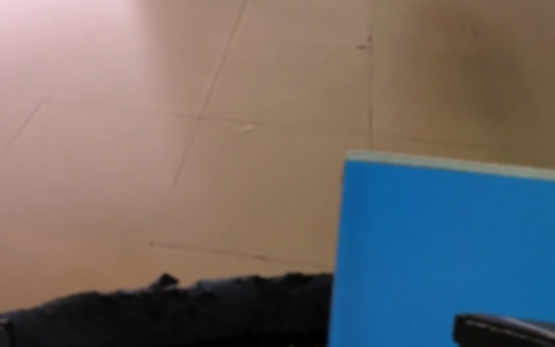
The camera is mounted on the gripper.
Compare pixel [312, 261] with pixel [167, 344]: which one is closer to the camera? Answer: pixel [167, 344]
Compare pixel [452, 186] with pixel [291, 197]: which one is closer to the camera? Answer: pixel [452, 186]
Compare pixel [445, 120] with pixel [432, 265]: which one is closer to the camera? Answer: pixel [432, 265]
